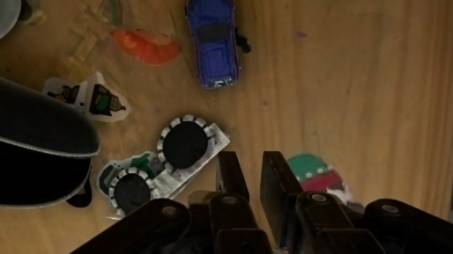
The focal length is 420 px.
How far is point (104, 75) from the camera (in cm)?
32.4
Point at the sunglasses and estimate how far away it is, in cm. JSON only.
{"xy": [174, 147], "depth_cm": 33.4}
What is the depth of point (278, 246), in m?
0.141
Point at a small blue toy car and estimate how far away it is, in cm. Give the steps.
Position in the image: (221, 65)
Opposite edges: (193, 40), (234, 34)
Span in pixels = sqrt((234 - 193)^2 + (40 - 34)^2) = 41 px
Real span ≈ 2.8 cm
Depth = focal length * real span / span in pixels = 420 * 2.8 / 41 = 28.7 cm
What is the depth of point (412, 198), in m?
0.366
